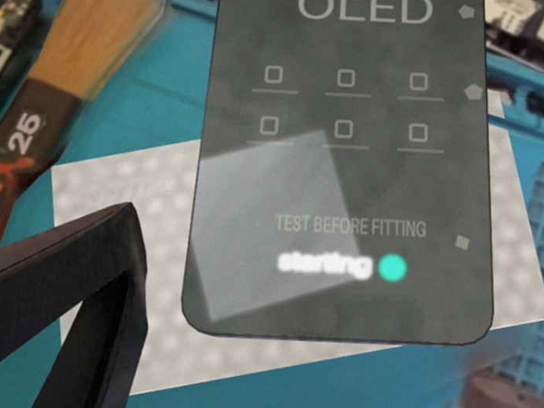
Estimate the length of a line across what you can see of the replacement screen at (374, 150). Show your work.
True size: about 7.3 cm
Endpoints: (201, 150), (487, 150)
Size in the image = 487 - 201 = 286 px
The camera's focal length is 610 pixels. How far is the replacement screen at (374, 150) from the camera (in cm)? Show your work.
Depth = focal length * true size / size in the image = 610 * 7.3 / 286 = 15.6 cm
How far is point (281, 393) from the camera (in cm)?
21.7
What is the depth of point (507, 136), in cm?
24.1
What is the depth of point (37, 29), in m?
0.253
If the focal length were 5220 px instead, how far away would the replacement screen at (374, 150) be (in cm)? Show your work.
Depth = focal length * true size / size in the image = 5220 * 7.3 / 286 = 133.2 cm
